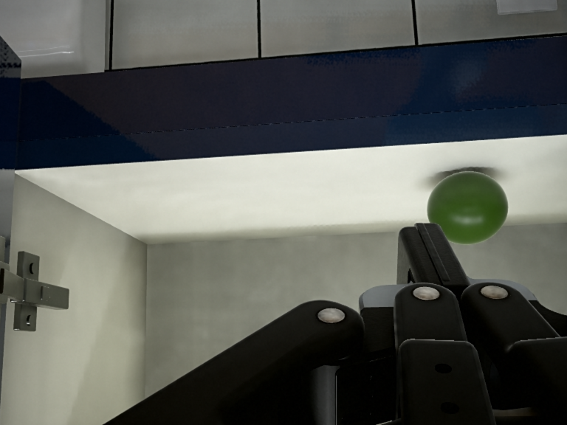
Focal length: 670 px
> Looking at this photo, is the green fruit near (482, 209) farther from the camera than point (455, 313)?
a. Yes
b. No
a
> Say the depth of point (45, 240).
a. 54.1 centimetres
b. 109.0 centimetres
a
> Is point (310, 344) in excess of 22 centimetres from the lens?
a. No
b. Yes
a
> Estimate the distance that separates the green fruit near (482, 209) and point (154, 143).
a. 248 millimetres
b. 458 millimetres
a
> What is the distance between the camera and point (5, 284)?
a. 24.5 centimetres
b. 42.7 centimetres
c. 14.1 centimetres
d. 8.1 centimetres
b
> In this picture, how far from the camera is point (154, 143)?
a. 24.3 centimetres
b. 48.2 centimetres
b
